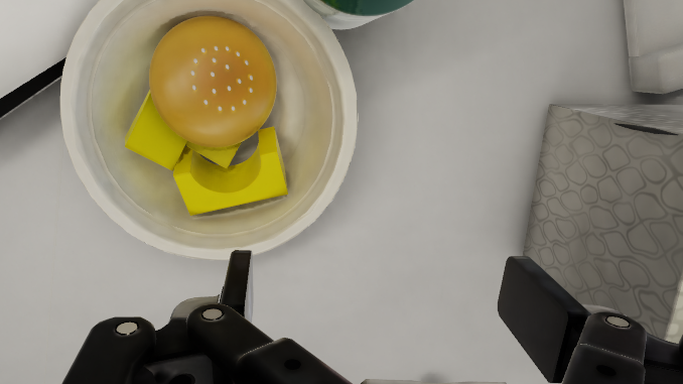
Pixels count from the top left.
Query: Could you work out the distance between the toy bun @ 227,88 and the spot at pixel 544,190 in inches? A rough figure will do.
Result: ~8 in
Query: From the camera, how far is the toy bun @ 227,88 in inches? A rough figure will do.
Result: ~11 in
Query: I'd like the distance from the camera to the spot at pixel 681,377. Measure in inches. A rough figure will do.
Result: ~5 in
Query: Say whether the yellow arch block @ 196,172 is located less than 5.8 in from the camera that shot this. Write 1 for yes and 0 for no.
Result: 0
